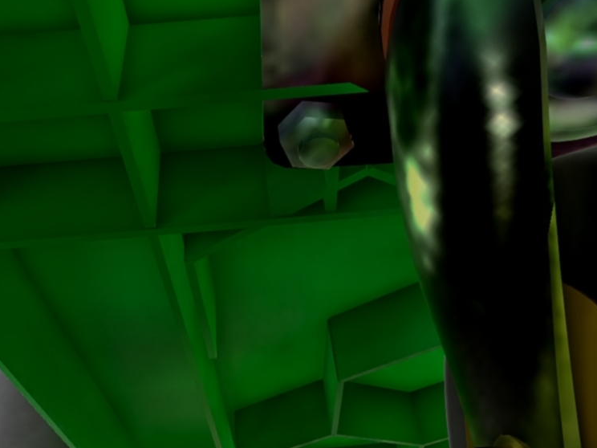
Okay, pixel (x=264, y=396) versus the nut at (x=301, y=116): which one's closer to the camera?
the nut at (x=301, y=116)
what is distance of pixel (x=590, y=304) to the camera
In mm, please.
about 66mm
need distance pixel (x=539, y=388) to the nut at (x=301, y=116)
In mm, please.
about 59mm
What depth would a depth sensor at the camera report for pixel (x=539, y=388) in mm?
about 70mm
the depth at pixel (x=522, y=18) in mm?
about 62mm
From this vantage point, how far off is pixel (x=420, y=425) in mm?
about 270mm
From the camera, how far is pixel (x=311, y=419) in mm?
about 251mm
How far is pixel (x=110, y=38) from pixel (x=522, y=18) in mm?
about 70mm
